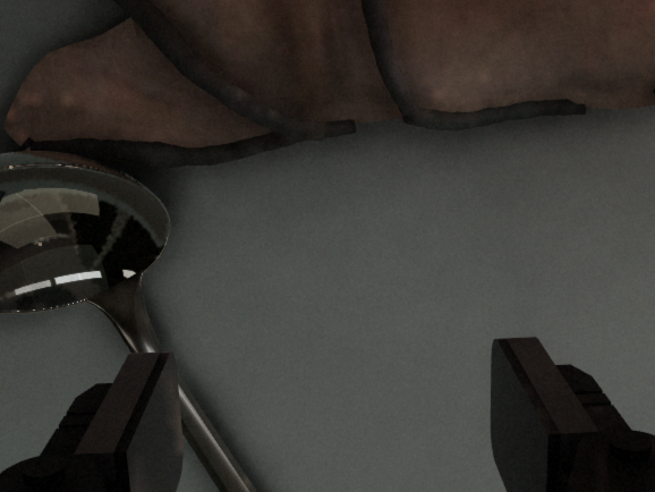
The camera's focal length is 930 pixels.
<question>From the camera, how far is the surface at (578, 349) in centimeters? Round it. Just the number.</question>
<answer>29</answer>
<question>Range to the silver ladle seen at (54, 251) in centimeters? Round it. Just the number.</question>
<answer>27</answer>
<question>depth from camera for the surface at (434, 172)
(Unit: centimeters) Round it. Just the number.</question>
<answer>27</answer>
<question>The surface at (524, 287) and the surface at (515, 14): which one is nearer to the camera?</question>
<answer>surface at (515, 14)</answer>
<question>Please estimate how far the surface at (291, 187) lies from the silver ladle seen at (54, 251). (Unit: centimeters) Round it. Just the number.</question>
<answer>7</answer>
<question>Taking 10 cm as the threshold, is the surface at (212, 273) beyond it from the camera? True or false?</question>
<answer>true</answer>
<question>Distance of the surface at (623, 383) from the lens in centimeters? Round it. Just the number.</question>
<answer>29</answer>
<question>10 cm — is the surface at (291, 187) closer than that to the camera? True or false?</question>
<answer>false</answer>
